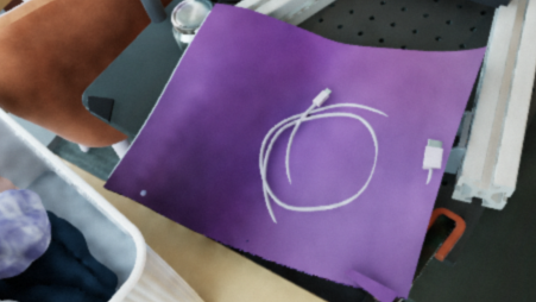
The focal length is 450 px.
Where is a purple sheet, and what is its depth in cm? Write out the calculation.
Position in the image: (200, 109)
Opposite edges: (162, 90), (441, 178)
Size in the image = √((441 − 162)² + (178 − 90)²) = 293 px
Real size ≈ 27.0 cm
Distance from the camera = focal length × real size / size in the image = 450 × 27.0 / 293 = 41.5 cm
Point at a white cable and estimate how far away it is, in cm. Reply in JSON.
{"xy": [322, 95], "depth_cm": 43.3}
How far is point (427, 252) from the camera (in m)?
0.342
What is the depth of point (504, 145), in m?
0.358
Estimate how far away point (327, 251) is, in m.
0.362
